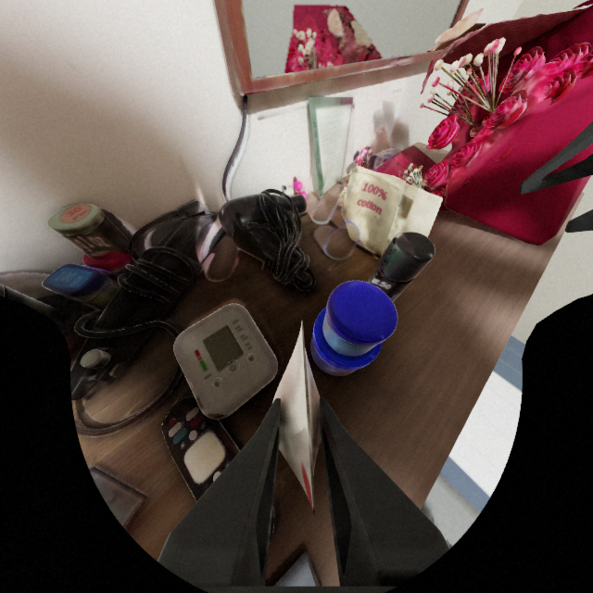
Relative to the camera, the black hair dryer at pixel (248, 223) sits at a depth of 30 cm.
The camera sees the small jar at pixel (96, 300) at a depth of 24 cm.
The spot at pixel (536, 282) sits 32 cm from the camera.
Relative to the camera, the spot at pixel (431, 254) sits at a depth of 18 cm.
